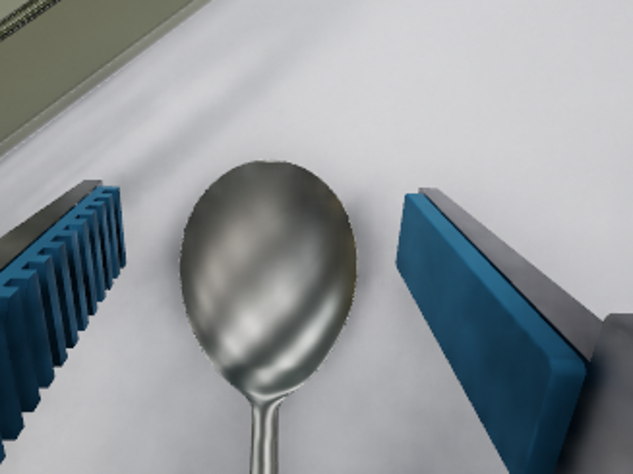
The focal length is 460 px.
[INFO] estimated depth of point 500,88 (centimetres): 12.2
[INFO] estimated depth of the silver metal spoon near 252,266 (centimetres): 10.1
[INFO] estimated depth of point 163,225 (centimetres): 10.6
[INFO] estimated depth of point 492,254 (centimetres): 6.4
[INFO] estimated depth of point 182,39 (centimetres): 11.5
